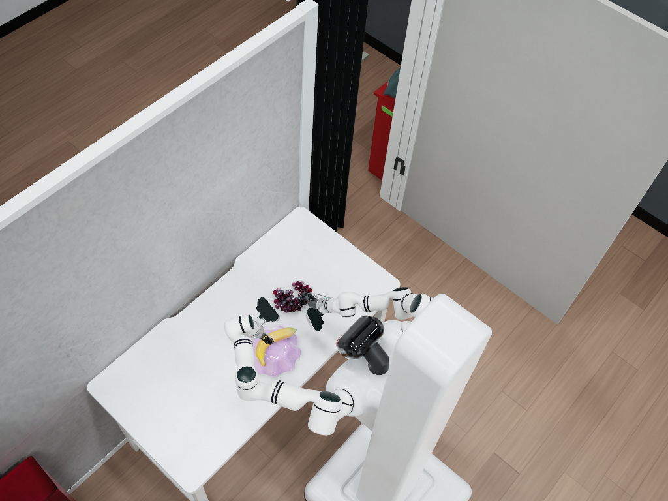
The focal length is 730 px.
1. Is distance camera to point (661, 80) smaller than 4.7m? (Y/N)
Y
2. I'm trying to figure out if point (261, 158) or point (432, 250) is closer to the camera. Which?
point (261, 158)
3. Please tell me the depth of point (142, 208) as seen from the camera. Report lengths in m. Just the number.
2.38
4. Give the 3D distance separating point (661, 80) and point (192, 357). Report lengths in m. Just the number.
2.00
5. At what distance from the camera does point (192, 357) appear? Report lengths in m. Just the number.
2.87
